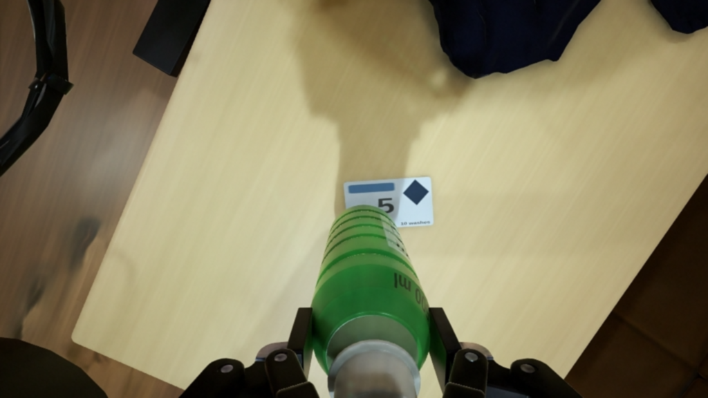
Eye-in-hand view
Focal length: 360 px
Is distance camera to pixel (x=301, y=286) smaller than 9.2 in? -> No
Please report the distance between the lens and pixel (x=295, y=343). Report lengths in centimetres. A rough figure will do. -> 15 cm
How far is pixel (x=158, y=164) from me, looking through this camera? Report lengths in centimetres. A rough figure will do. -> 34 cm
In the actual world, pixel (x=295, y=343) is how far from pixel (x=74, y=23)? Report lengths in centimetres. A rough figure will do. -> 91 cm
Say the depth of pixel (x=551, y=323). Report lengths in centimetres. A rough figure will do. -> 38 cm
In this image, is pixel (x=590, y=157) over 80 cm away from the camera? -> No
